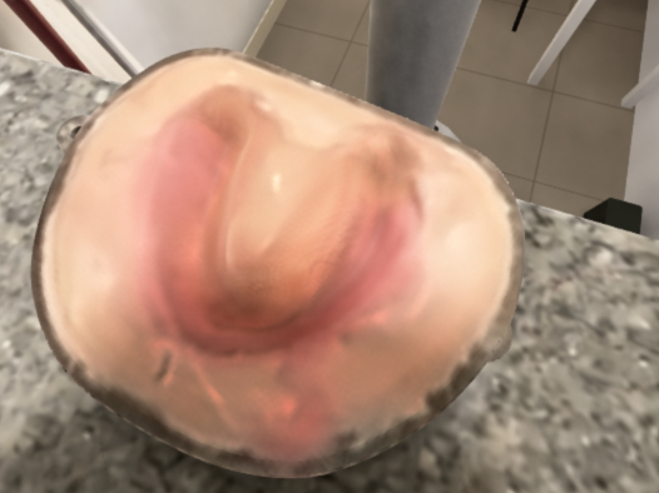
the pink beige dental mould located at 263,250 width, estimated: 11 centimeters.
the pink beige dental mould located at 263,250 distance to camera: 7 centimeters.
